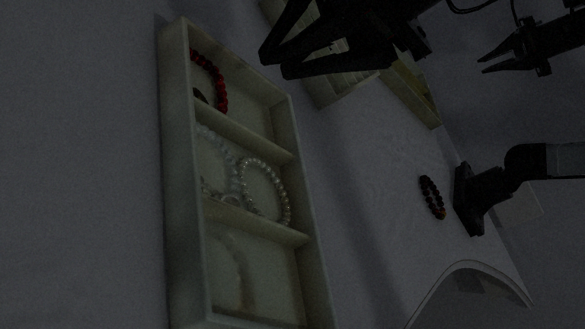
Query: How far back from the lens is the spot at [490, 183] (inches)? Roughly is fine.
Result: 38
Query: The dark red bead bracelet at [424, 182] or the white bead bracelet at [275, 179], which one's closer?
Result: white bead bracelet
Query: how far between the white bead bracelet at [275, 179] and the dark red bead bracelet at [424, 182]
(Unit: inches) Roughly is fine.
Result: 17
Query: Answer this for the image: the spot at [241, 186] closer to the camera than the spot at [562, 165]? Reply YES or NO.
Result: YES.
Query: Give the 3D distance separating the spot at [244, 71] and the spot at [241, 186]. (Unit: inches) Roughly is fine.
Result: 4
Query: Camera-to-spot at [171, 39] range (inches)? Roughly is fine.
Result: 16
